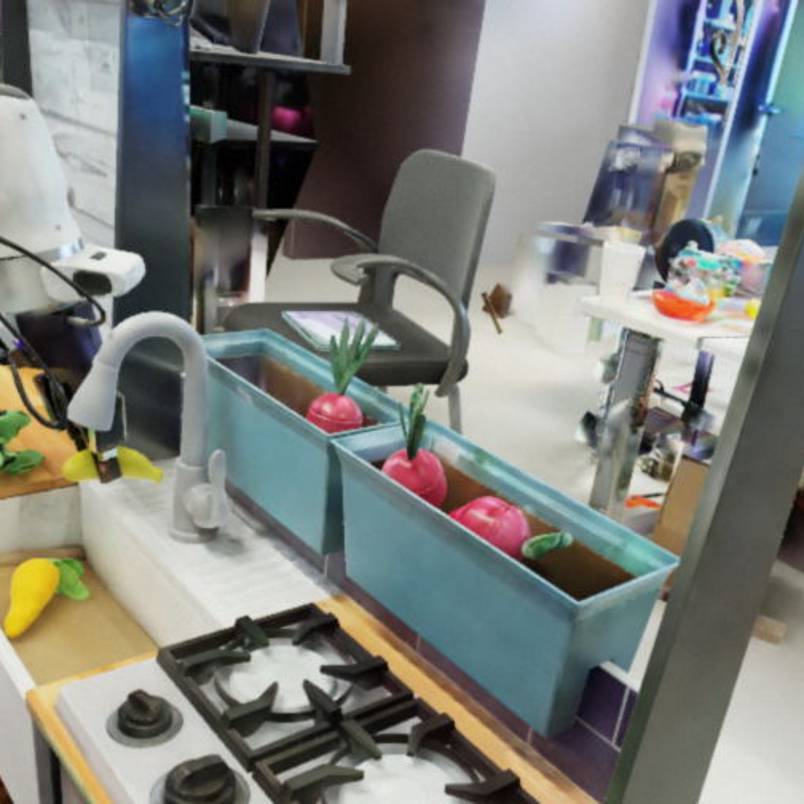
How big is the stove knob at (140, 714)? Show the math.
Actual span ≈ 3.7 cm
Edges: (119, 707), (170, 726)
Span in the image = sqrt((170 - 119)^2 + (726 - 707)^2) = 54 px
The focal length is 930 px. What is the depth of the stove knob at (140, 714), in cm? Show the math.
Depth = focal length * actual span / span in the image = 930 * 3.7 / 54 = 63.7 cm
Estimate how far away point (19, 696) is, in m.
0.686
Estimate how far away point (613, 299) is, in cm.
182.1
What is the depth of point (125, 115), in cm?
85.9
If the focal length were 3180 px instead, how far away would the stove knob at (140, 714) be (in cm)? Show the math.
Depth = focal length * actual span / span in the image = 3180 * 3.7 / 54 = 217.9 cm
